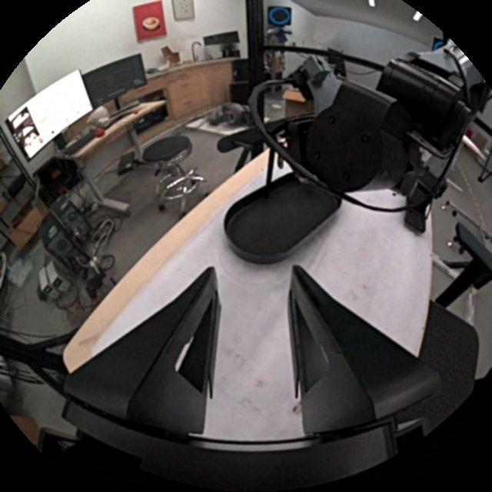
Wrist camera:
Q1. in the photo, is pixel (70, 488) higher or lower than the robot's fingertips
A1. lower

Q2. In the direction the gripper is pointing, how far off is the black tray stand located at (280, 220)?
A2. about 29.2 cm

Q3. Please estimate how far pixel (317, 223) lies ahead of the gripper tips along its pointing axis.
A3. about 28.5 cm

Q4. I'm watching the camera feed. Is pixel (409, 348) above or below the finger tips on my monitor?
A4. below

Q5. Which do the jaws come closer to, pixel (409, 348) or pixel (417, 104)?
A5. pixel (417, 104)

